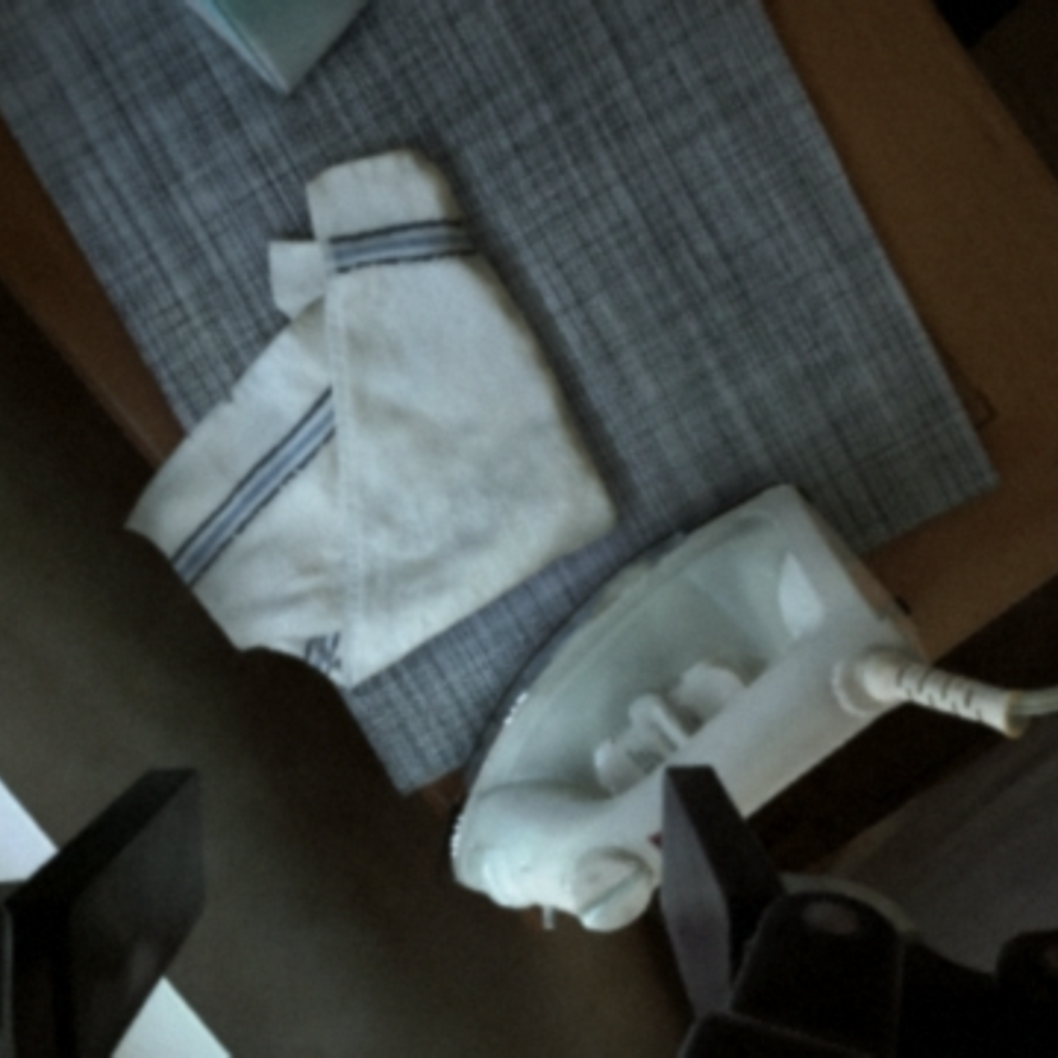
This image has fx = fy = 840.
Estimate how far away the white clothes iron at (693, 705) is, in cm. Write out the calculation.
Actual span ≈ 22.8 cm
Edges: (447, 823), (905, 604)
Apparent span = √((905 − 447)² + (823 − 604)²) = 508 px
Distance = focal length × actual span ÷ apparent span = 840 × 22.8 ÷ 508 = 37.7 cm
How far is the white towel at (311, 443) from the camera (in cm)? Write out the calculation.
Actual span ≈ 21.1 cm
Edges: (152, 540), (522, 317)
Apparent span = √((522 − 152)² + (540 − 317)²) = 432 px
Distance = focal length × actual span ÷ apparent span = 840 × 21.1 ÷ 432 = 41.0 cm
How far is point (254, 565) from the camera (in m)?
0.413
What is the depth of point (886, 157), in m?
0.389
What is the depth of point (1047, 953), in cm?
7.0
